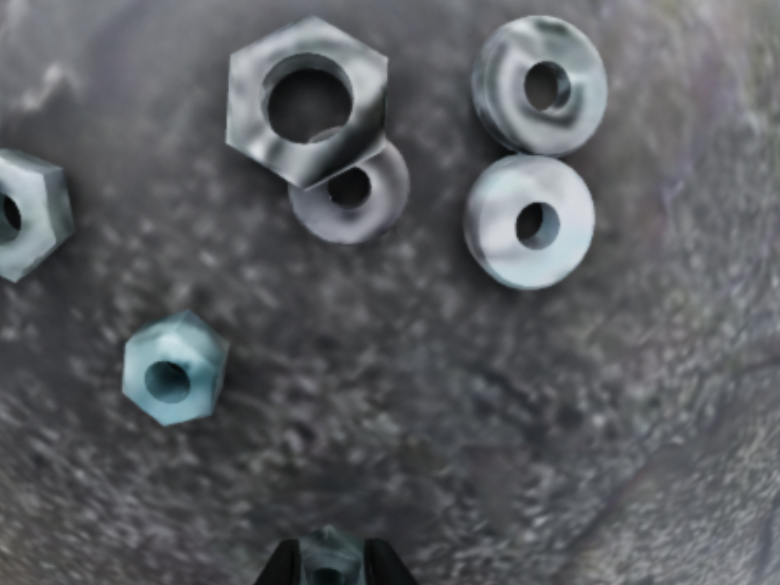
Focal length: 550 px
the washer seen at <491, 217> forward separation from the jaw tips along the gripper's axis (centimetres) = 1
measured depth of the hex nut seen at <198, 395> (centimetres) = 9
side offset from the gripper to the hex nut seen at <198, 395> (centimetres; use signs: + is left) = 2
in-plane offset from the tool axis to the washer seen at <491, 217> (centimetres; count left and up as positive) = -2, 6
